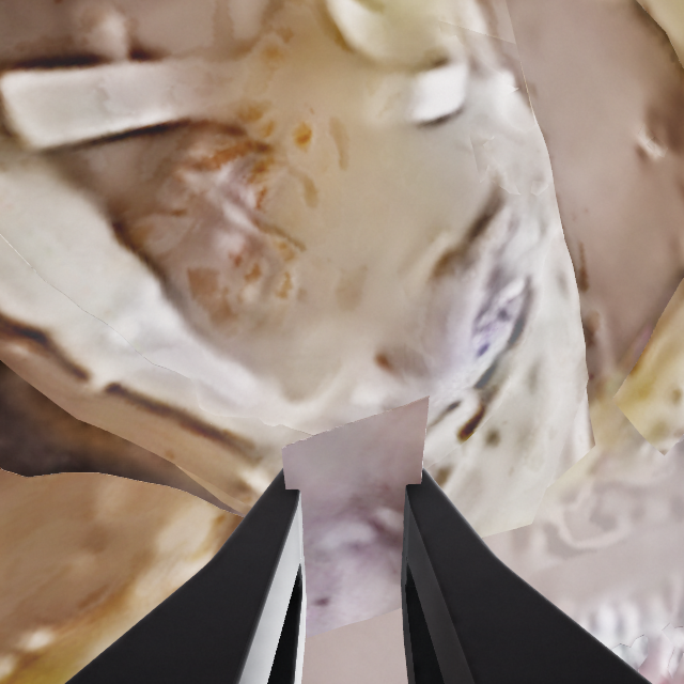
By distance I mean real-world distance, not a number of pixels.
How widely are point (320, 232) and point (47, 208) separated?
6.2cm

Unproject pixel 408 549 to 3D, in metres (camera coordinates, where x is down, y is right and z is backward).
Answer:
(0.028, 0.009, -0.095)

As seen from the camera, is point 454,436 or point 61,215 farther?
point 454,436

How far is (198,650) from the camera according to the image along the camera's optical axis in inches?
2.39

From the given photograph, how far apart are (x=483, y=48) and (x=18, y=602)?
0.556 feet

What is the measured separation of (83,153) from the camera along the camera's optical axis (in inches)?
6.52

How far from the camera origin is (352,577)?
108 mm

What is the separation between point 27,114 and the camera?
0.502ft

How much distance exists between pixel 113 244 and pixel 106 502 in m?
0.06

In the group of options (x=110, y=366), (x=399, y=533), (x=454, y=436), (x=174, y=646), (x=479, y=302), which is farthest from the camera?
(x=454, y=436)

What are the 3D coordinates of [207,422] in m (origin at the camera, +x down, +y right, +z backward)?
(0.018, -0.030, -0.159)

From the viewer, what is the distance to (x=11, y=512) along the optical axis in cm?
13.7

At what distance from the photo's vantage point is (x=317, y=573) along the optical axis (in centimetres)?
10.7

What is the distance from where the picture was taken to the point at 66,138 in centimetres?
16.2

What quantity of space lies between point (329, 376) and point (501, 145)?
0.266ft

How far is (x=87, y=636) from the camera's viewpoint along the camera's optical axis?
0.15 meters

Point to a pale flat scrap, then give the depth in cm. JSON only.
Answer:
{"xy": [386, 455], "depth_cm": 9.6}
